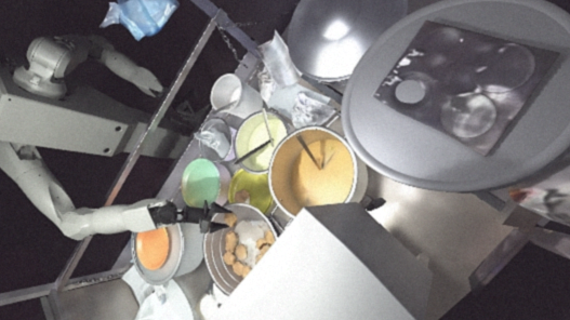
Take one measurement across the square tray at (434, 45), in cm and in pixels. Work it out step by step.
True span ≈ 32.0 cm
Edge pixels: (413, 37), (519, 111)
Span in the image = √((519 − 413)² + (111 − 37)²) = 129 px
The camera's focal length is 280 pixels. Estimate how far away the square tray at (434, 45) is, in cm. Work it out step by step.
Depth = focal length × true span / span in the image = 280 × 32.0 / 129 = 69.5 cm
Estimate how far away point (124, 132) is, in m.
1.266
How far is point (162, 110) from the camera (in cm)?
116.6
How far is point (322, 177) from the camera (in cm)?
107.7
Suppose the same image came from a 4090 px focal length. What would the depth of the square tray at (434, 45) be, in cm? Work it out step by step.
Depth = focal length × true span / span in the image = 4090 × 32.0 / 129 = 1014.6 cm
